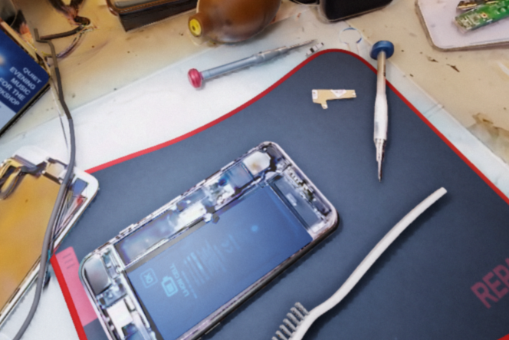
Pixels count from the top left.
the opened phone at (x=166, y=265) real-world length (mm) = 157
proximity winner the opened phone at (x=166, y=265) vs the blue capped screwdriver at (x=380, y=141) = opened phone
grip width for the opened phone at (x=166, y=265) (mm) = 78
